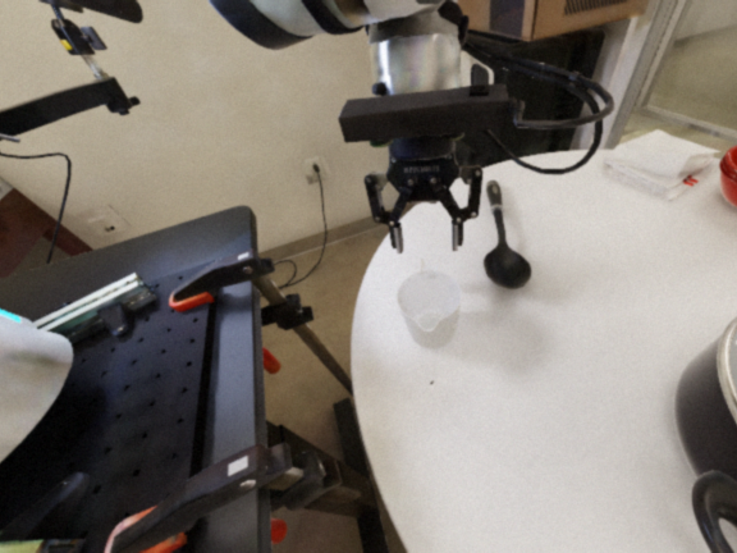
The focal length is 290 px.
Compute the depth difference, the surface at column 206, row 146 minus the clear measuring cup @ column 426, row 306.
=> 34.8 inches
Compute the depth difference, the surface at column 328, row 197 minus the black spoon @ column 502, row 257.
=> 44.7 inches
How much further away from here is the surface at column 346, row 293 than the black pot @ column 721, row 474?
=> 52.3 inches
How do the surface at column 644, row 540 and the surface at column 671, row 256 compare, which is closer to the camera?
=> the surface at column 644, row 540
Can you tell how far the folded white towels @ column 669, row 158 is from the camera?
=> 18.7 inches
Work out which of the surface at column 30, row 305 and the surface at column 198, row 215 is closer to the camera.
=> the surface at column 30, row 305
